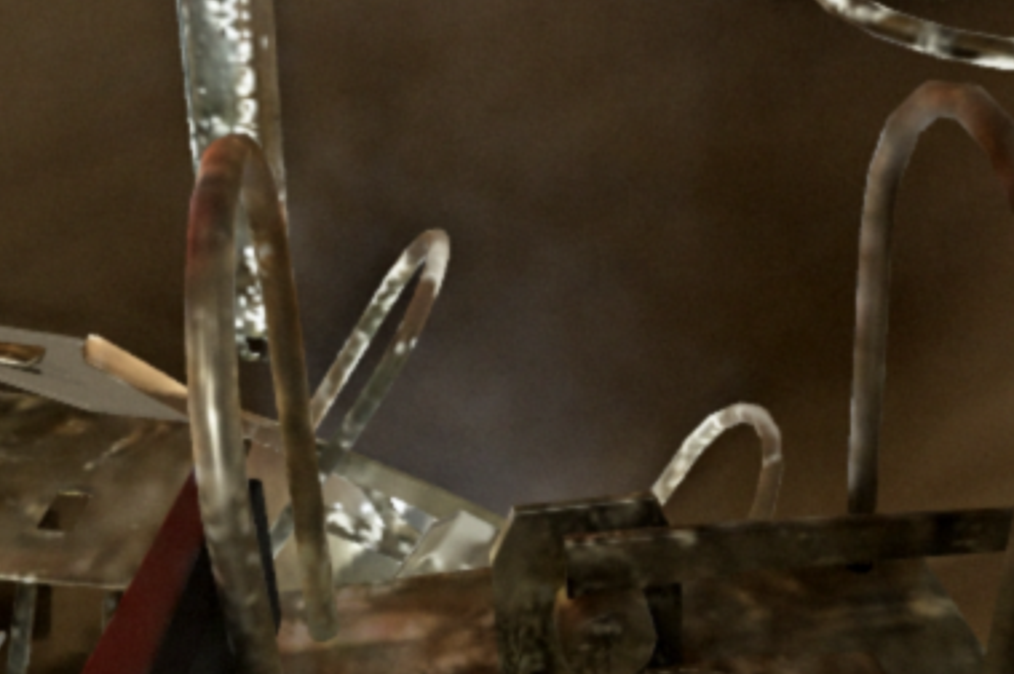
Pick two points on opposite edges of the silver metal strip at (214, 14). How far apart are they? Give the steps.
Real span ≈ 1.8 cm
Endpoints: (179, 18), (272, 10)
Span in the image = √((272 − 179)² + (18 − 10)²) = 93 px
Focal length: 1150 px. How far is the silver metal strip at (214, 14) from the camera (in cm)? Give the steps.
Distance = focal length × real span / span in the image = 1150 × 1.8 / 93 = 22.3 cm
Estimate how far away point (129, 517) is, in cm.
23.2
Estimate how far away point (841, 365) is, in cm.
26.1
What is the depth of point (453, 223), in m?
0.244
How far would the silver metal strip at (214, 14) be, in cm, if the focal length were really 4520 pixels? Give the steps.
Distance = focal length × real span / span in the image = 4520 × 1.8 / 93 = 87.5 cm
